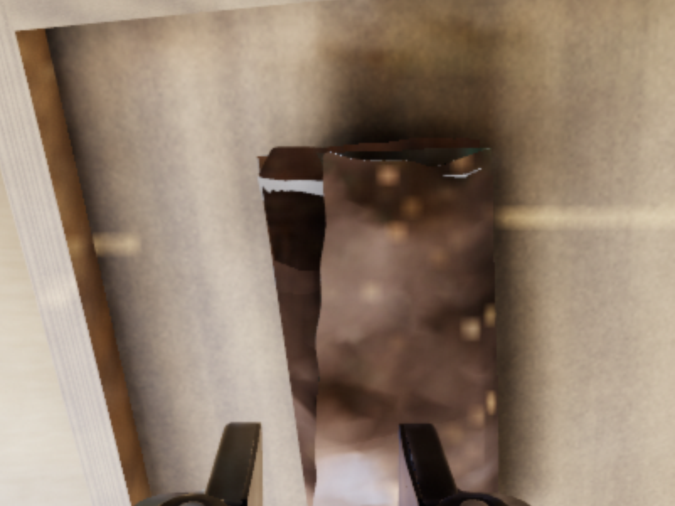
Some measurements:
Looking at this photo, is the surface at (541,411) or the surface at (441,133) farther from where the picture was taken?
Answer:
The surface at (541,411)
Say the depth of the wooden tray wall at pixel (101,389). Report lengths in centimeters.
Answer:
18.1 cm
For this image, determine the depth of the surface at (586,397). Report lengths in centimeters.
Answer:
21.4 cm
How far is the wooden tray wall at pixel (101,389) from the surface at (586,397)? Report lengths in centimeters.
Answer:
10.7 cm
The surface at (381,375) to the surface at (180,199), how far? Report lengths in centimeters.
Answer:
5.2 cm
